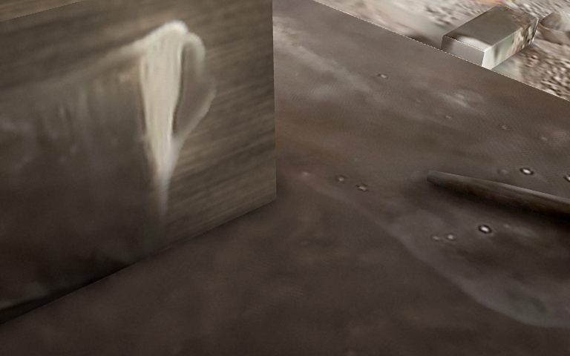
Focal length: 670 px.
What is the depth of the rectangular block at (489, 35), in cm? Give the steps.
Actual span ~ 4.7 cm
Edge pixels: (478, 15), (504, 60)
Span in the image = sqrt((504 - 478)**2 + (60 - 15)**2) = 52 px
Distance from the camera = focal length * actual span / span in the image = 670 * 4.7 / 52 = 60.6 cm
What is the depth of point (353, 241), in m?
0.348
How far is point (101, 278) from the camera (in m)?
0.328
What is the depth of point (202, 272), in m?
0.332
